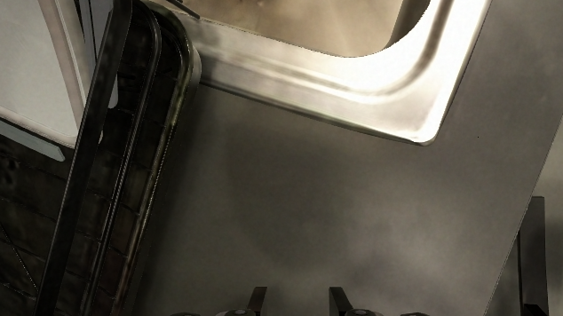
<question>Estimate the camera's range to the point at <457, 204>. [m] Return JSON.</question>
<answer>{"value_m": 0.227}</answer>
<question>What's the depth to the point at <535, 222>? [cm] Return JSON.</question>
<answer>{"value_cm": 91.7}</answer>
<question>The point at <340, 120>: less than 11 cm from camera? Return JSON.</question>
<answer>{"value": false}</answer>
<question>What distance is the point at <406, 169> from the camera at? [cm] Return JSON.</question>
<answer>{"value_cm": 23.3}</answer>
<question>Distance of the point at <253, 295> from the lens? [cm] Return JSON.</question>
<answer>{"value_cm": 17.4}</answer>
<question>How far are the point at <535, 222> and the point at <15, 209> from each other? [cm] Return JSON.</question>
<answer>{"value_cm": 104.1}</answer>
